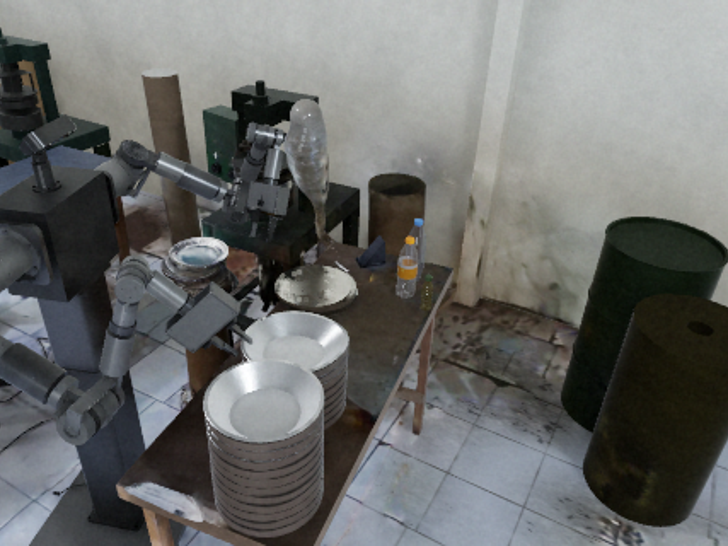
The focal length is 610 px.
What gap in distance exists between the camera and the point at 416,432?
8.511ft

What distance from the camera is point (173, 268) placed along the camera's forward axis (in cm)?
235.7

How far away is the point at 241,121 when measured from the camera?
2.54 meters

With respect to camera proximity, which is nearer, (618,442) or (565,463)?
(618,442)

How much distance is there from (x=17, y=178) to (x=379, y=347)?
1977 mm

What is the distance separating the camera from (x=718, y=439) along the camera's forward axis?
2065 mm

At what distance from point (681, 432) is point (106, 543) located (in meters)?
1.96

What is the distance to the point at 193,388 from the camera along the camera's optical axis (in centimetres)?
263.8

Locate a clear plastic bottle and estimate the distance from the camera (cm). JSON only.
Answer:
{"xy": [408, 258], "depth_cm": 195.6}

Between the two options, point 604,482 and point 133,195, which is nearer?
point 133,195

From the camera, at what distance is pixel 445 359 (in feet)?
9.98

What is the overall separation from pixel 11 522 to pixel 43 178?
4.512ft

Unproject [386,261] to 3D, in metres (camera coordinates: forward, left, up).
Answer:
(2.243, -0.080, 0.041)

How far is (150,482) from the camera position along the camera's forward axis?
1369 mm

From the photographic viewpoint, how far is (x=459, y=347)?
10.257ft

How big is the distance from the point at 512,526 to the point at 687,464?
2.073 ft

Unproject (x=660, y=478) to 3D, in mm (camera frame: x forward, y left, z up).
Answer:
(2160, -1022, -709)

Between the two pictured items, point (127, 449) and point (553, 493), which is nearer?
point (127, 449)
